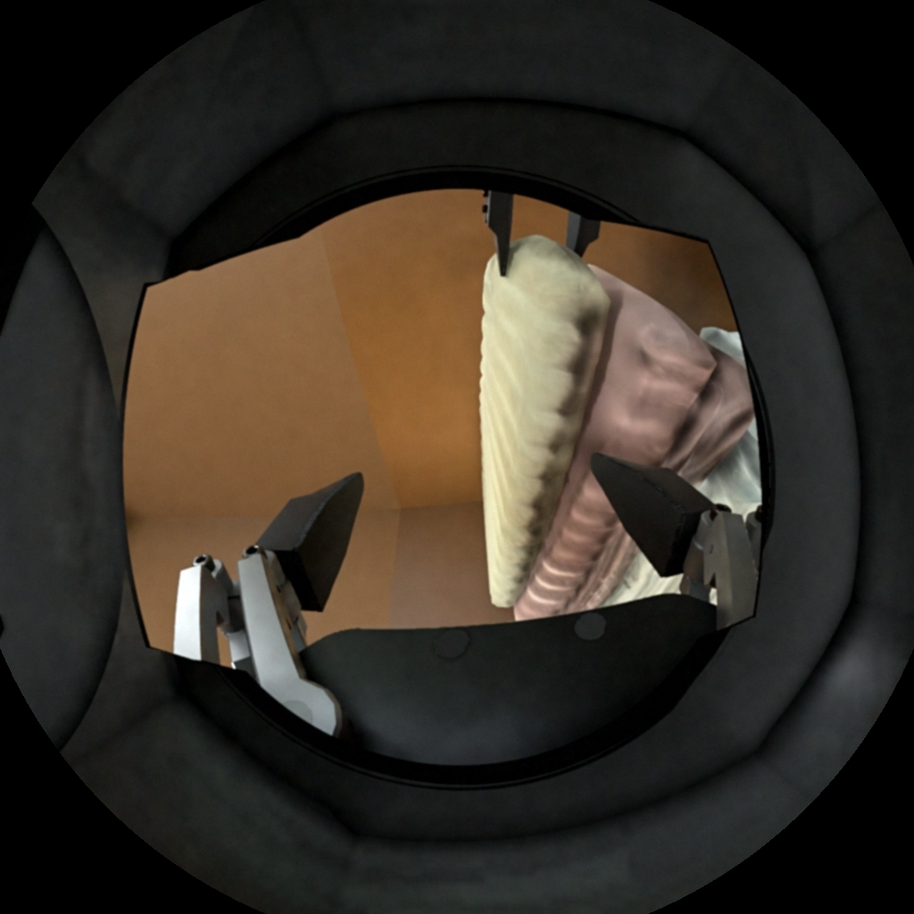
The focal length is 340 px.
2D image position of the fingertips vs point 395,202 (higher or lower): lower
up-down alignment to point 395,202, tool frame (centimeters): 19.8 up
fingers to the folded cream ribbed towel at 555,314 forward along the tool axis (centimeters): 5.4
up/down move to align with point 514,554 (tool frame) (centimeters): 13.9 down
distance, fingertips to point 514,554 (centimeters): 18.8
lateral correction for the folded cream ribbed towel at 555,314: right
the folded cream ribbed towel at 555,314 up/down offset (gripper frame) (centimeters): 6.1 up
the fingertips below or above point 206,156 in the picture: below
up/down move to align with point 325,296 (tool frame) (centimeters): 10.0 up
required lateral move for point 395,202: left
